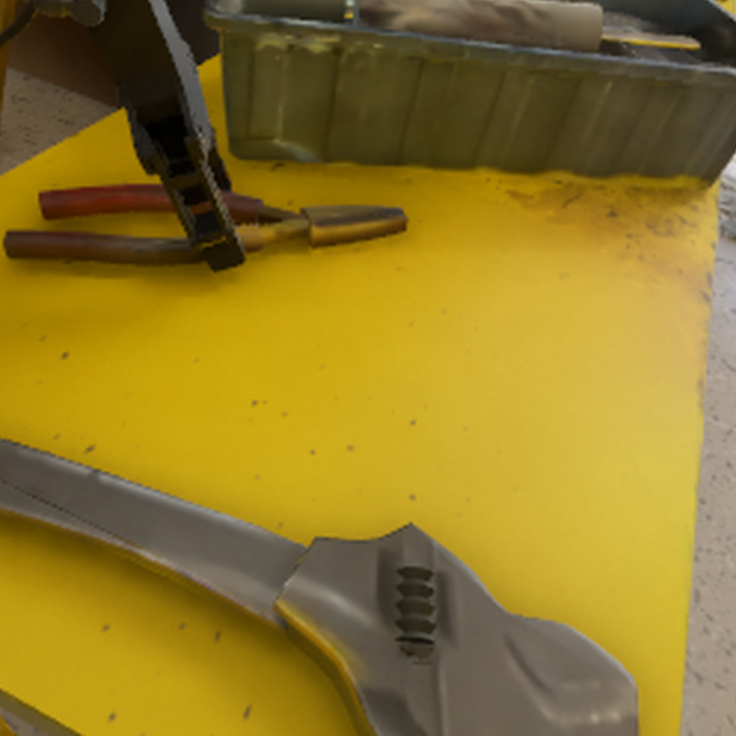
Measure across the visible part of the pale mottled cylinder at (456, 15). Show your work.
True size ≈ 13.6 cm
Opposite edges: (353, 6), (602, 30)
Size in pixels = √((602 - 353)² + (30 - 6)²) = 250 px
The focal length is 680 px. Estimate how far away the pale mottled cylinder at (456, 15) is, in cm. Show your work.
Depth = focal length · true size / size in pixels = 680 · 13.6 / 250 = 37.0 cm
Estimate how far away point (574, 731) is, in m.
0.184
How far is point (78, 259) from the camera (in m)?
0.321
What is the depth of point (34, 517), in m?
0.216
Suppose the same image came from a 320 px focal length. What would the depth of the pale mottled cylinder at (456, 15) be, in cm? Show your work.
Depth = focal length · true size / size in pixels = 320 · 13.6 / 250 = 17.4 cm
